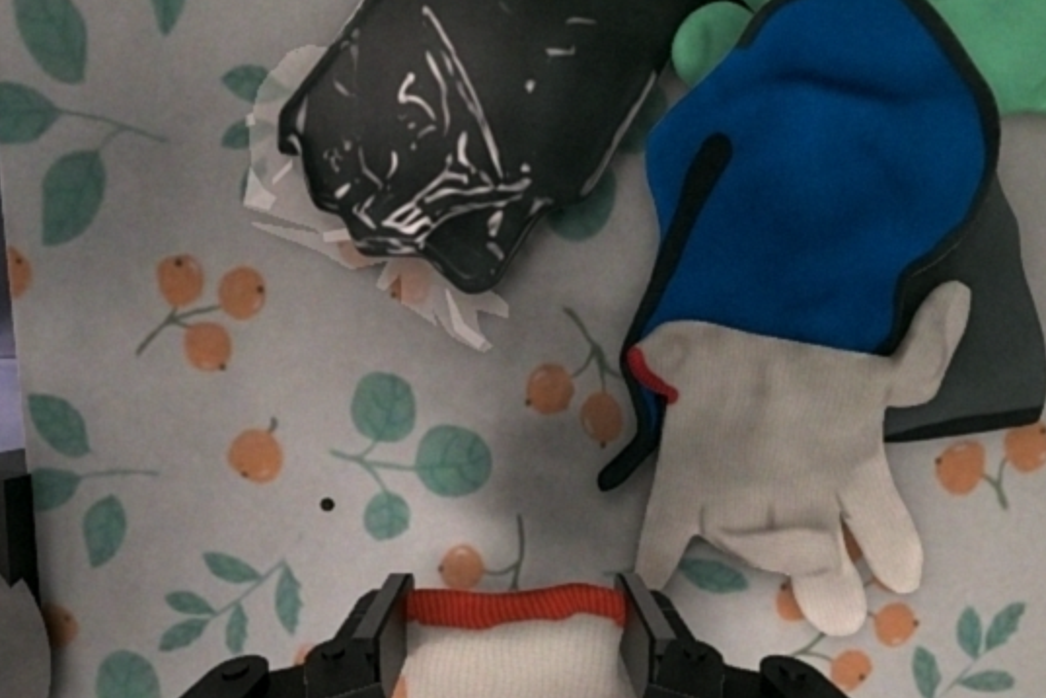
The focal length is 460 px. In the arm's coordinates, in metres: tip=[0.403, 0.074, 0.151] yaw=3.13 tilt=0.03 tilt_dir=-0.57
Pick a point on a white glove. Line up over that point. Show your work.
White glove: pixel (780, 500)
Where the gripper would land: (517, 533)
Error right in the picture ≈ 0.113 m
Error up in the picture ≈ 0.019 m
Picture right, in the arm's axes = (cos(yaw), sin(yaw)) = (cos(3.13), sin(3.13)) = (-1.000, 0.012)
Picture up, in the arm's axes = (-sin(yaw), cos(yaw)) = (-0.012, -1.000)
Move = error right × picture right + error up × picture up = 0.113 × (-1.000, 0.012) + 0.019 × (-0.012, -1.000) = (-0.113, -0.018) m
Target = tip + move = (0.403, 0.074) + (-0.113, -0.018) = (0.290, 0.056) m
Length of the move = √((-0.113)² + (-0.018)²) = 0.114 m
Lined up before moving (within 0.02 m)? 0.114 ≥ 0.02, so no
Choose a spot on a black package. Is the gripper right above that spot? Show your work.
Black package: pixel (548, 38)
Where the gripper would land: (517, 533)
Error right in the picture ≈ 0.012 m
Error up in the picture ≈ 0.199 m
Picture right, in the arm's axes = (cos(yaw), sin(yaw)) = (cos(3.13), sin(3.13)) = (-1.000, 0.012)
Picture up, in the arm's axes = (-sin(yaw), cos(yaw)) = (-0.012, -1.000)
Move = error right × picture right + error up × picture up = 0.012 × (-1.000, 0.012) + 0.199 × (-0.012, -1.000) = (-0.014, -0.199) m
Target = tip + move = (0.403, 0.074) + (-0.014, -0.199) = (0.389, -0.125) m
Length of the move = √((-0.014)² + (-0.199)²) = 0.199 m
Lined up (within 0.02 m)? 0.199 ≥ 0.02, so no
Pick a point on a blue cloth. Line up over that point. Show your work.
Blue cloth: pixel (904, 147)
Where the gripper would land: (517, 533)
Error right in the picture ≈ 0.145 m
Error up in the picture ≈ 0.158 m
Picture right, in the arm's axes = (cos(yaw), sin(yaw)) = (cos(3.13), sin(3.13)) = (-1.000, 0.012)
Picture up, in the arm's axes = (-sin(yaw), cos(yaw)) = (-0.012, -1.000)
Move = error right × picture right + error up × picture up = 0.145 × (-1.000, 0.012) + 0.158 × (-0.012, -1.000) = (-0.147, -0.156) m
Target = tip + move = (0.403, 0.074) + (-0.147, -0.156) = (0.256, -0.082) m
Length of the move = √((-0.147)² + (-0.156)²) = 0.214 m
Lined up before moving (within 0.02 m)? 0.214 ≥ 0.02, so no
